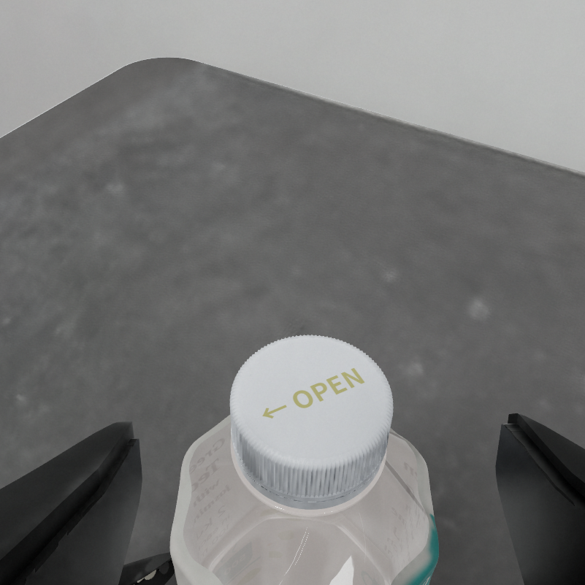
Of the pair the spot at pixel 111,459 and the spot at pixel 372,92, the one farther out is the spot at pixel 372,92.
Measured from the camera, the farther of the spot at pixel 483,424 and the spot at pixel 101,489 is the spot at pixel 483,424.
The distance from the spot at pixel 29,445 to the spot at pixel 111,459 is 30 cm.
